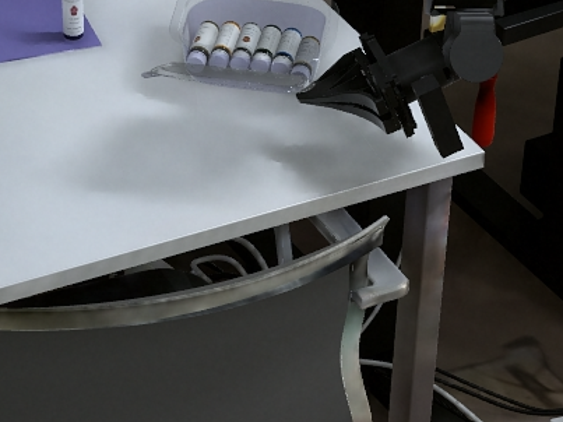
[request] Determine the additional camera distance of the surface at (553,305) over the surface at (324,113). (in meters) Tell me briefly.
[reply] That's about 0.97 m.
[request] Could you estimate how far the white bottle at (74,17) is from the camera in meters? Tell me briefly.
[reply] I'd say 3.14 m.
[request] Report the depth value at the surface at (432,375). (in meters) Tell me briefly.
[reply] It's roughly 3.18 m from the lens.
